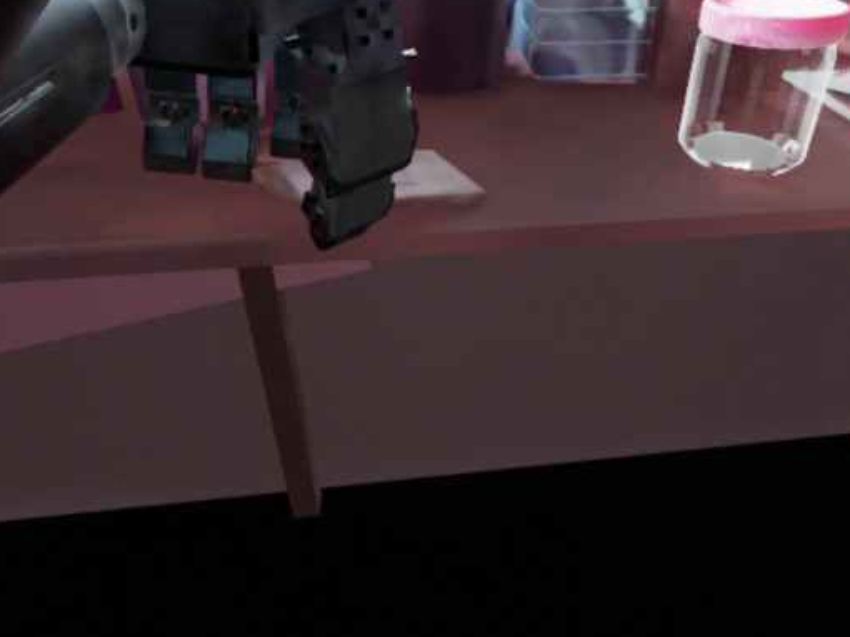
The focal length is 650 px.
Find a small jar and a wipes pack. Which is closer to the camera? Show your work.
Small jar: at (729, 87), depth ≈ 38.5 cm
Wipes pack: at (610, 27), depth ≈ 54.5 cm
Depths: 38.5 < 54.5
Closer: small jar
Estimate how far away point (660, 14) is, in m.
0.529
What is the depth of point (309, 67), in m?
0.229
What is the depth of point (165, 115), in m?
0.360
